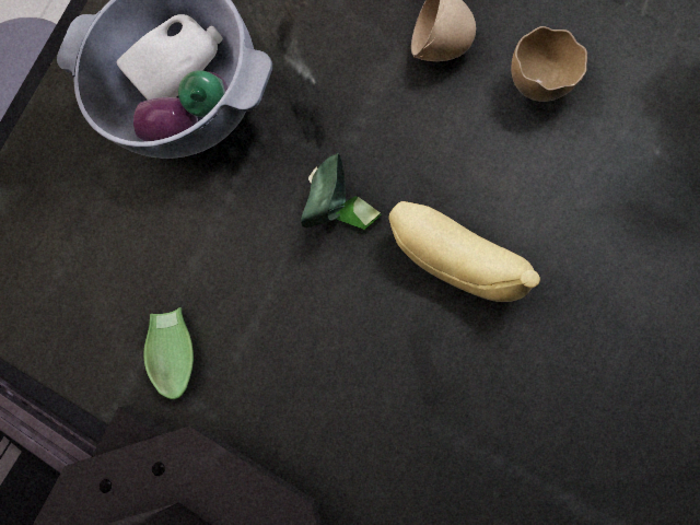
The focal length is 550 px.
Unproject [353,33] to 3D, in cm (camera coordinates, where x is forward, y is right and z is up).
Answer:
(38.5, 0.3, 16.1)

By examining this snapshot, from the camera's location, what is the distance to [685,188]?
319mm

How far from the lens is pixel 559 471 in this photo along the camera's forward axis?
304 mm

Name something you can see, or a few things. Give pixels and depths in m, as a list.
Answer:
- egg shell [447,42]: 0.336 m
- toy banana [454,258]: 0.305 m
- white jug [152,69]: 0.376 m

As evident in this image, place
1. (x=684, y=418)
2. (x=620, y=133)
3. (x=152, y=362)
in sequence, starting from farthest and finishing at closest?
(x=152, y=362)
(x=620, y=133)
(x=684, y=418)

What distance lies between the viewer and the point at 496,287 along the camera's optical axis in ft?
0.97

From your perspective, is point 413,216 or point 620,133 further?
point 620,133

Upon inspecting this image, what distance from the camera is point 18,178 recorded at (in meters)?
0.42

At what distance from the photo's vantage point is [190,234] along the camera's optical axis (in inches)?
15.02

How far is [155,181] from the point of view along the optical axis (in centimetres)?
39.6

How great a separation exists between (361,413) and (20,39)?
0.84 metres

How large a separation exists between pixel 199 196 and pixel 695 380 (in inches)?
12.87

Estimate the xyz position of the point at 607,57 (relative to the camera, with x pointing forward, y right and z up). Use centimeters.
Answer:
(34.4, 16.2, 12.9)

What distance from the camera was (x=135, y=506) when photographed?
318mm

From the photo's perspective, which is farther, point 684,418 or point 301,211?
point 301,211

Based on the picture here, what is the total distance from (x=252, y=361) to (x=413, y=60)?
0.750 feet

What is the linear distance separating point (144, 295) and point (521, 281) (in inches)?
9.91

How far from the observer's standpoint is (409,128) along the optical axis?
36.2cm
